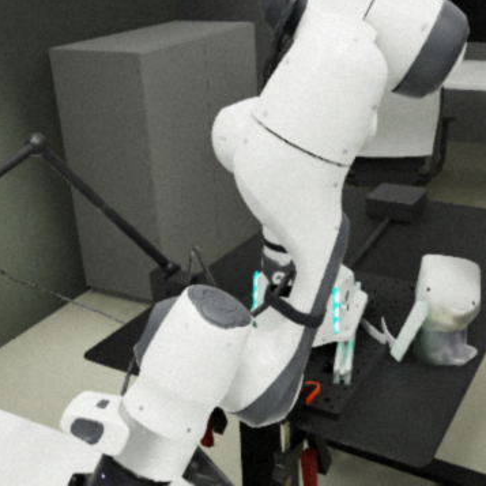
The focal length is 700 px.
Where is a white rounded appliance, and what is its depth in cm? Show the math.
Pixel: (436, 311)
Edge pixels: (393, 355), (479, 271)
Size in pixels = √((479 − 393)² + (355 − 271)²) = 120 px
Physical size ≈ 19.7 cm
Depth = focal length × physical size / size in pixels = 700 × 19.7 / 120 = 114.9 cm
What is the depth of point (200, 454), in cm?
74.9
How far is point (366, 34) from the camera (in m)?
0.655
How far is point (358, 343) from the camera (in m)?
1.161
